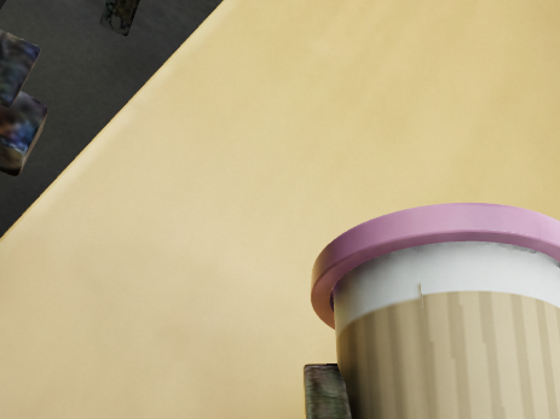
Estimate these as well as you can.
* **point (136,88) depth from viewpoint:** 1216 mm
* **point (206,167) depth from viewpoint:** 249 mm
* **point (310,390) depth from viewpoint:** 152 mm
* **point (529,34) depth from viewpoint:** 334 mm
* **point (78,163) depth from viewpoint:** 235 mm
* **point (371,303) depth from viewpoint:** 154 mm
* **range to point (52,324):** 211 mm
